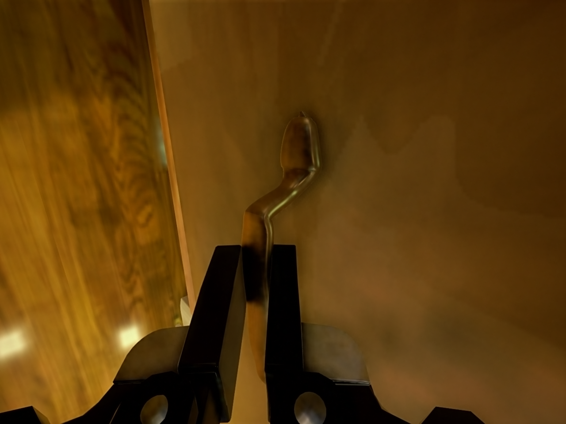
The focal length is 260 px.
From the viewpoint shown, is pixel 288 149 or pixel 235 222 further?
pixel 235 222

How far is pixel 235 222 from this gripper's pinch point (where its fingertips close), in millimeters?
58

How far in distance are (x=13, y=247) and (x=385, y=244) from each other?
0.67 meters

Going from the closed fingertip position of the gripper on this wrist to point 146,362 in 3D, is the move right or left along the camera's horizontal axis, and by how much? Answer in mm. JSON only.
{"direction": "left", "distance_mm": 19}

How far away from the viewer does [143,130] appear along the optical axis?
1.911 ft

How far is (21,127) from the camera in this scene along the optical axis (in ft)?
1.49

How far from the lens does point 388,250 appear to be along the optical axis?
0.241 feet

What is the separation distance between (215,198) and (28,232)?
1.844 ft

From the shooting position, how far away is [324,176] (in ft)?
0.28

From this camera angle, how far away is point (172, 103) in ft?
0.53

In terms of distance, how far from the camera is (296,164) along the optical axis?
0.08 metres

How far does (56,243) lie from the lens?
52.0cm

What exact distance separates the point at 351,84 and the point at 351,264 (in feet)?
0.18

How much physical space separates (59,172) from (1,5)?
0.27m

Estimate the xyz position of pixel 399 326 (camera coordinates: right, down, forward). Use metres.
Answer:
(0.034, 0.034, 0.076)

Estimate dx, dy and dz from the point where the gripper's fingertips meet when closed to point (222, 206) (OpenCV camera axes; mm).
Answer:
(-26, -21, 60)

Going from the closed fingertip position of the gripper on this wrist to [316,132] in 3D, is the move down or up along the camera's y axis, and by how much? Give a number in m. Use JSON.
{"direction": "up", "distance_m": 0.042}

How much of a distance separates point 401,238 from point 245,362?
14.5 cm

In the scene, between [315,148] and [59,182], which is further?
[59,182]

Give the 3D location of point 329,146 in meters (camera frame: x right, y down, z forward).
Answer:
(0.014, -0.020, 0.081)

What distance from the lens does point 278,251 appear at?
73 millimetres

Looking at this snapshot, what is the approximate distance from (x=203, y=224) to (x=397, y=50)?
0.14m

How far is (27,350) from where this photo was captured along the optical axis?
0.52m

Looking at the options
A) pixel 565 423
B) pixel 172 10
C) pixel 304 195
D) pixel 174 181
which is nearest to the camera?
pixel 565 423

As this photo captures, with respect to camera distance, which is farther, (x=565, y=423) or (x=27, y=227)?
(x=27, y=227)

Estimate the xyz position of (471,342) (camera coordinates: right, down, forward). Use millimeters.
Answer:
(46, 32, 62)

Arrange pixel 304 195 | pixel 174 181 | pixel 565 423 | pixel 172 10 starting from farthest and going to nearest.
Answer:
pixel 174 181 > pixel 172 10 > pixel 304 195 > pixel 565 423
